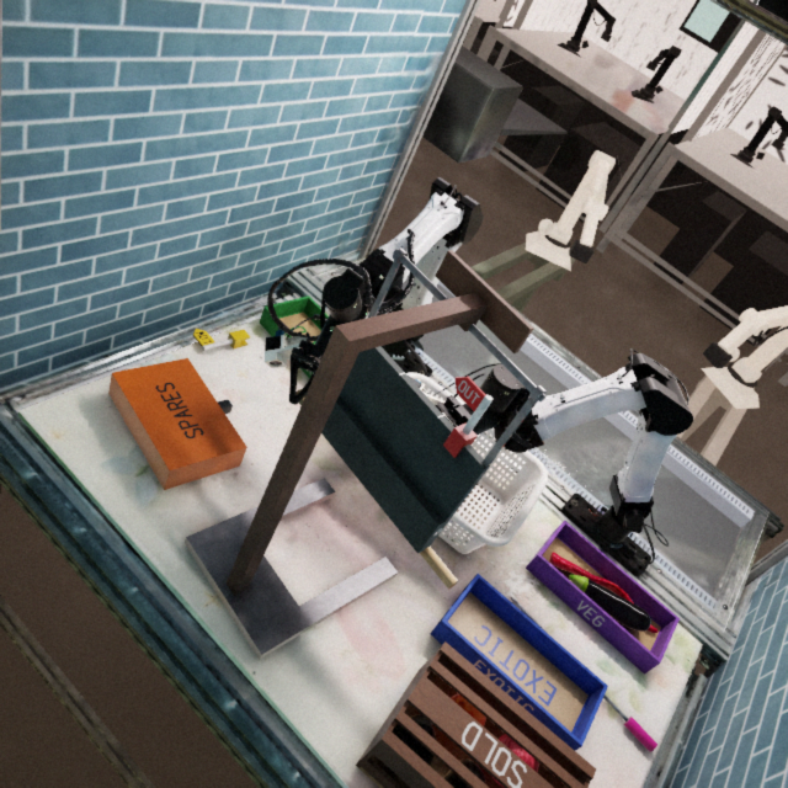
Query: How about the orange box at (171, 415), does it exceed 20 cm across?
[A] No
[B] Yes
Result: A
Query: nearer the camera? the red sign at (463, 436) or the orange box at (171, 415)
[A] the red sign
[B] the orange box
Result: A
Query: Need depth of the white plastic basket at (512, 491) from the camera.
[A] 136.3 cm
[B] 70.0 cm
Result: A
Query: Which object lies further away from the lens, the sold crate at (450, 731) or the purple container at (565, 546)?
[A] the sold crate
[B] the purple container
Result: B
